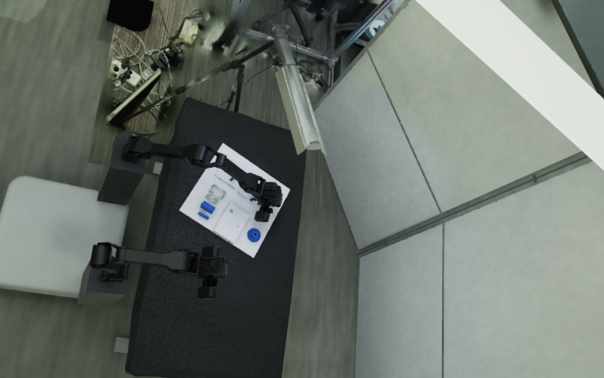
**Question:** From the camera, how far is the power supplies at (x=170, y=62)?
**Answer:** 315 cm

**Question:** Estimate the camera's range to the pale yellow block at (x=189, y=25).
**Answer:** 327 cm

**Question:** Depth to the overhead bar at (x=300, y=102), please.
**Answer:** 164 cm

**Question:** From where this photo was taken, how far away is the spot at pixel (x=255, y=347)?
**Answer:** 213 cm

**Question:** Does the camera see the spot at pixel (x=303, y=91) at a greater distance than the spot at pixel (x=33, y=266)? True or false?
**Answer:** false

**Question:** distance camera the spot at pixel (x=266, y=327)
**Answer:** 218 cm

